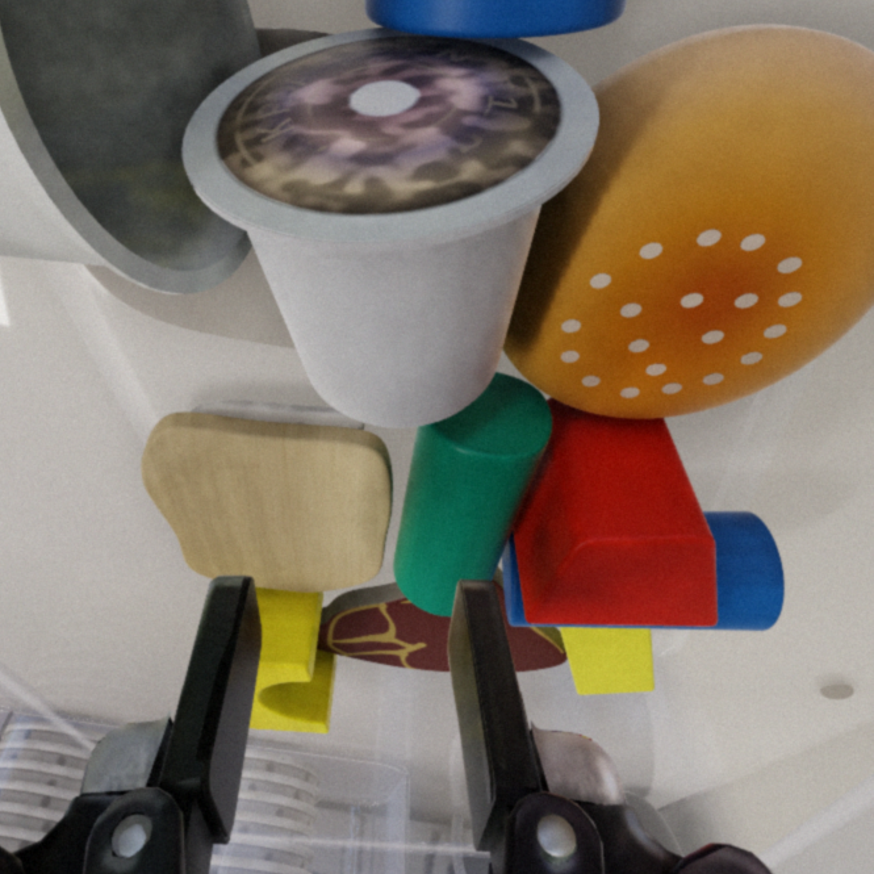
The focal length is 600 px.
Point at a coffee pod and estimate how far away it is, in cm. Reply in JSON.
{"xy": [338, 178], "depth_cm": 6.4}
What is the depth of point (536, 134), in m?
0.07
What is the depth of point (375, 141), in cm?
6.7
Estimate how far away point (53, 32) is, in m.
0.09
